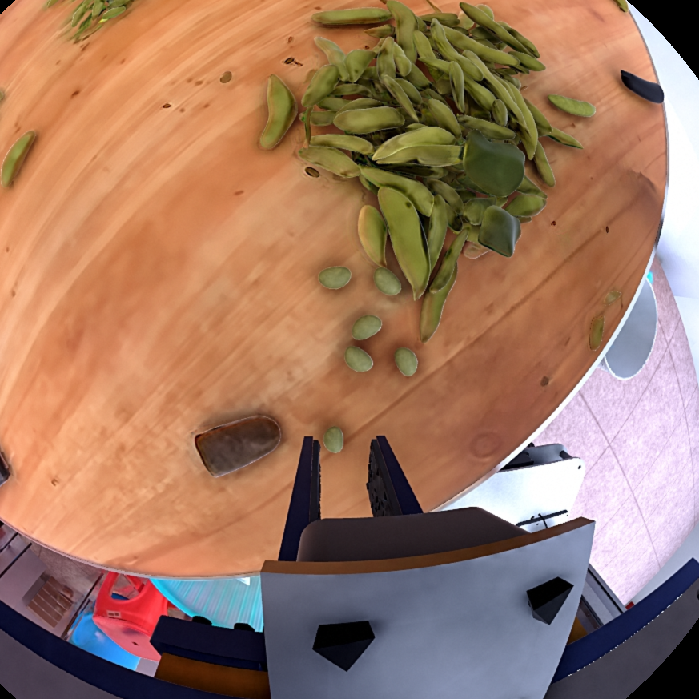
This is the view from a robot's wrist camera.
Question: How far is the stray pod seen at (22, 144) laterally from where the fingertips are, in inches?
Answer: Best guess: 8.0 inches to the left.

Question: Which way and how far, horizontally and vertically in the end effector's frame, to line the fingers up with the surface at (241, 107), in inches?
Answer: You'd move 1.9 inches to the left and 6.4 inches up.

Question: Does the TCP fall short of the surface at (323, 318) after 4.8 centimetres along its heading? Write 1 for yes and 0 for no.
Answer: 0

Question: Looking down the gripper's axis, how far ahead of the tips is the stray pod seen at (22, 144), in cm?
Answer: 2.2 centimetres forward.

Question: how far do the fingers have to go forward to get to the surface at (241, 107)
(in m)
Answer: About 0.028 metres along the axis.

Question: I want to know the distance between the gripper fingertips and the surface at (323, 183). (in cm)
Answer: Around 12.2 centimetres to the surface at (323, 183).

